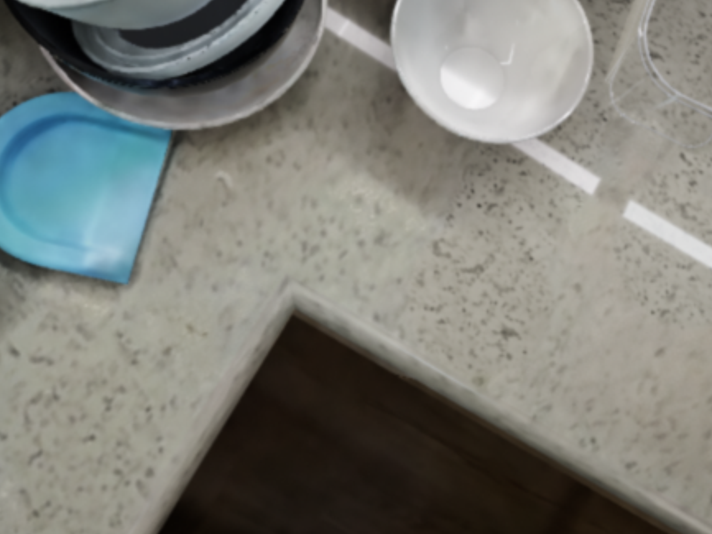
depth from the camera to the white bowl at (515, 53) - 438 millimetres
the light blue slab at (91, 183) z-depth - 410 millimetres
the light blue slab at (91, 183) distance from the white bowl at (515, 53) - 292 millimetres
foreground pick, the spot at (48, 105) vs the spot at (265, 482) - the spot at (48, 105)
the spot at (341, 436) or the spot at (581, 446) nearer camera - the spot at (581, 446)
